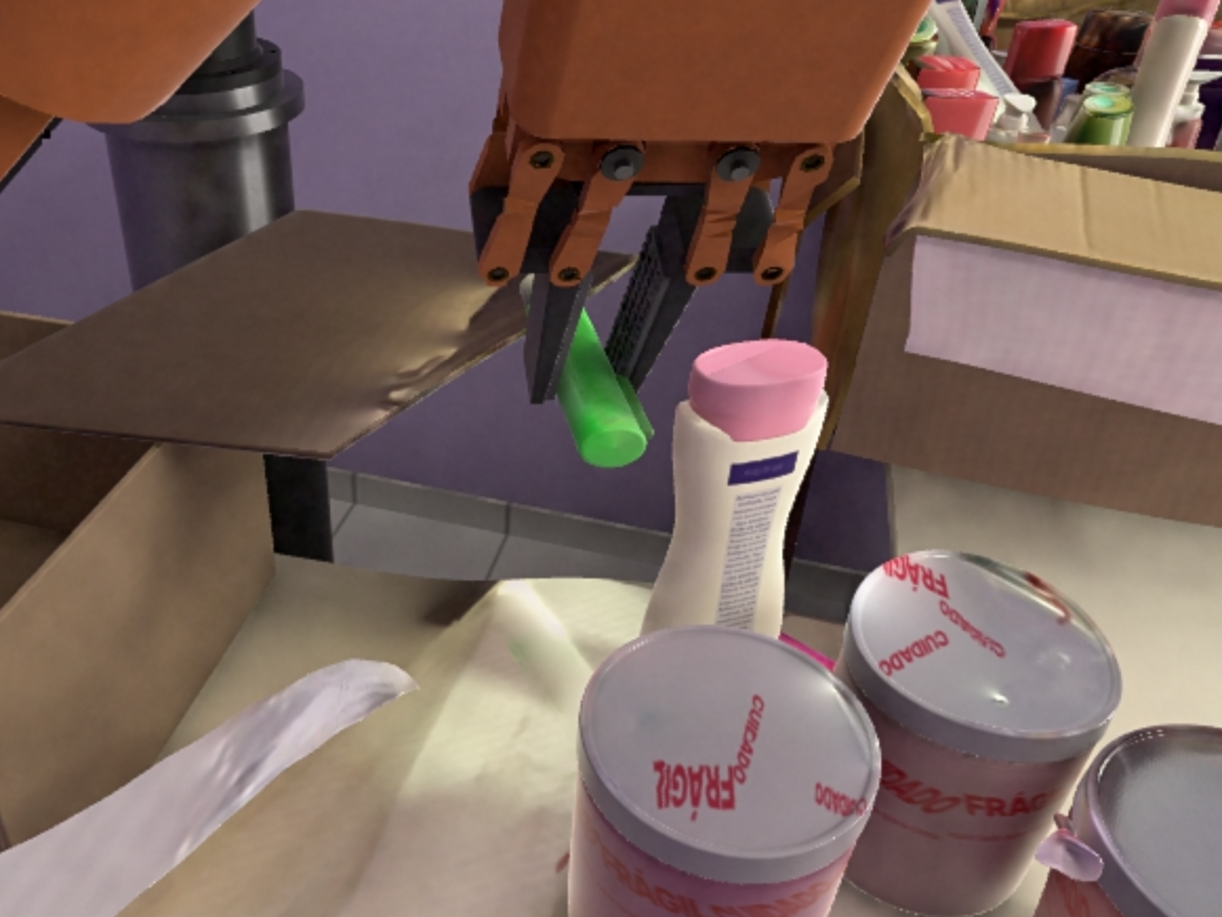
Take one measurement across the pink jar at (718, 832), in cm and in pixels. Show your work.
Real size ≈ 9.1 cm
Edges: (576, 774), (840, 882)
Size in pixels = √((840 - 576)² + (882 - 774)²) = 285 px
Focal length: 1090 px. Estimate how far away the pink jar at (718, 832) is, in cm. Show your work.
Depth = focal length · real size / size in pixels = 1090 · 9.1 / 285 = 34.8 cm
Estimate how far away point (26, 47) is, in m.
0.14
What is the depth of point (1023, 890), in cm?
44.1
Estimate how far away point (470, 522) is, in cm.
225.4
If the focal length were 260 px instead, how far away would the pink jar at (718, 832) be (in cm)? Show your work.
Depth = focal length · real size / size in pixels = 260 · 9.1 / 285 = 8.3 cm
